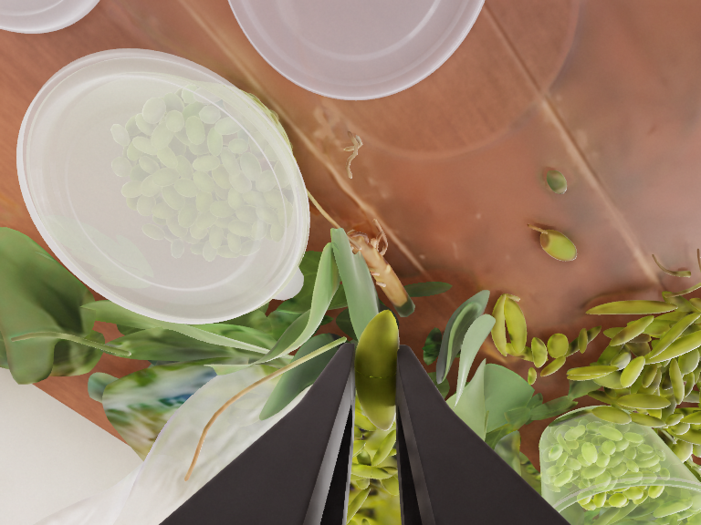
Question: Say the depth of pixel <671, 374>. I need it in cm.
Answer: 26.7 cm.

Question: So is pixel <616, 499> further from the camera than 70 cm, would you say?
Answer: No.

Question: Is it the lid at <184, 204> or the small green pod at <556, 243> that's farther from the camera?
Answer: The small green pod.

Question: Tell me the distance between the small green pod at <556, 243> and pixel <467, 334>. I need it in cm.
Answer: 7.1 cm.

Question: If you measured from the camera, would pixel <326, 347> or pixel <664, 386> be closer?
Answer: Pixel <326, 347>.

Question: need distance pixel <616, 499> to the lid at <184, 204>
I need it in cm.
Answer: 35.6 cm.

Question: How far is pixel <326, 347> to pixel <671, 374>? I need it in cm.
Answer: 21.8 cm.

Question: What's the depth of pixel <294, 347> in this frame? I need it in cm.
Answer: 18.3 cm.

